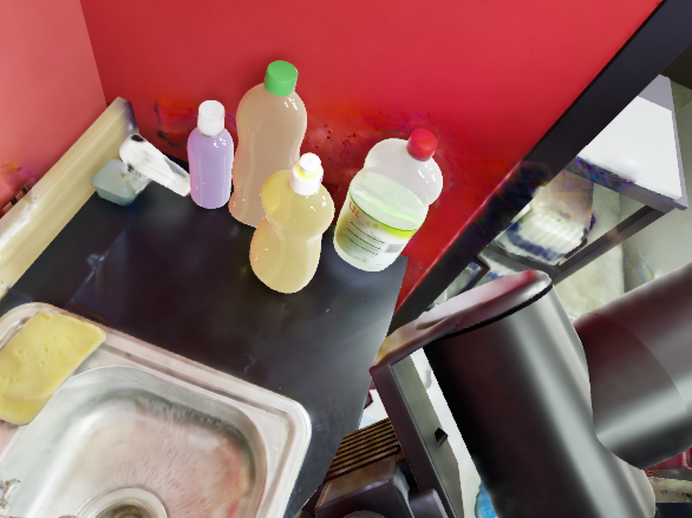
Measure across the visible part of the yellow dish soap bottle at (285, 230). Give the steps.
Real size ≈ 7.8 cm
Endpoints: (260, 222), (321, 243)
Size in the image = √((321 - 260)² + (243 - 222)²) = 65 px
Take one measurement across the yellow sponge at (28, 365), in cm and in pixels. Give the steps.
Real size ≈ 7.5 cm
Endpoints: (6, 344), (57, 391)
Size in the image = √((57 - 6)² + (391 - 344)²) = 69 px
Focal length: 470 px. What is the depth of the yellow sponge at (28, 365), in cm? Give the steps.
Depth = focal length × real size / size in the image = 470 × 7.5 / 69 = 51.1 cm
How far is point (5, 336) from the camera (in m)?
0.533
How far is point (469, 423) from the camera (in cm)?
22.7
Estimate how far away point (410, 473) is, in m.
0.225
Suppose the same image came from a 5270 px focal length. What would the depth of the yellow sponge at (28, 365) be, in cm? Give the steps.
Depth = focal length × real size / size in the image = 5270 × 7.5 / 69 = 572.8 cm
